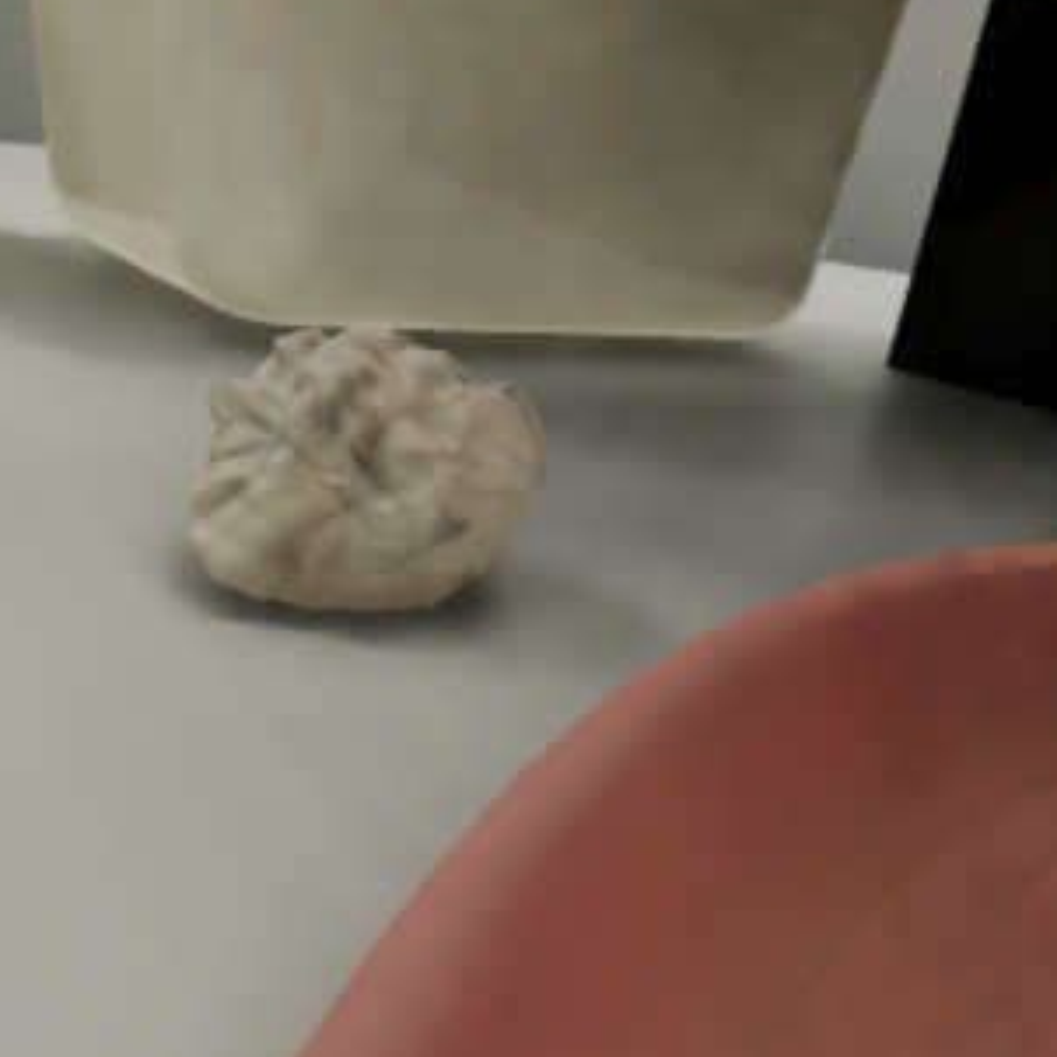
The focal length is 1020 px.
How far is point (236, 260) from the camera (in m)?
0.242
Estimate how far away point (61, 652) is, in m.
0.102
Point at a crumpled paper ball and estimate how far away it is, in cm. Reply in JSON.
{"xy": [355, 519], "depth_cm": 11.4}
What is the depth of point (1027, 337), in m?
0.322
